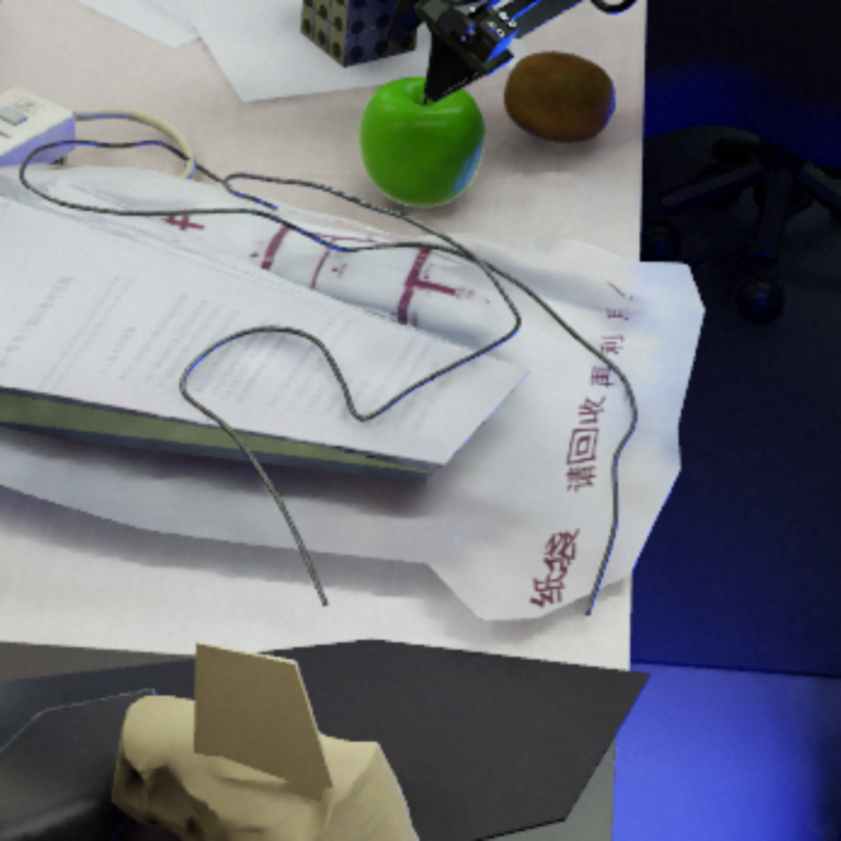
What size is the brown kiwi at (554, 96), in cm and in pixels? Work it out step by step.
True span ≈ 7.1 cm
Opposite edges: (504, 96), (614, 96)
Span in pixels = 614 − 504 = 110 px
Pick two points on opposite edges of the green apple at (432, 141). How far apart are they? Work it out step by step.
True span ≈ 7.7 cm
Opposite edges: (358, 141), (484, 141)
Span in pixels = 484 − 358 = 126 px
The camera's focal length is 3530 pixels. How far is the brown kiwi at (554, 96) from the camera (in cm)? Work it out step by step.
Distance = focal length × true span ÷ span in pixels = 3530 × 7.1 ÷ 110 = 227.8 cm
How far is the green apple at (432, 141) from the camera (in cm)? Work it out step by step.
Distance = focal length × true span ÷ span in pixels = 3530 × 7.7 ÷ 126 = 215.7 cm
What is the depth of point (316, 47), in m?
2.379
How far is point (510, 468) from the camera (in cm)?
192.9
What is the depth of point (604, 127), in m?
2.262
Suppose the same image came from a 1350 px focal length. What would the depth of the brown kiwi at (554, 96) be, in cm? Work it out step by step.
Distance = focal length × true span ÷ span in pixels = 1350 × 7.1 ÷ 110 = 87.1 cm
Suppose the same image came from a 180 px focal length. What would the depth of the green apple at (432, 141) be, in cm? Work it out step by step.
Distance = focal length × true span ÷ span in pixels = 180 × 7.7 ÷ 126 = 11.0 cm
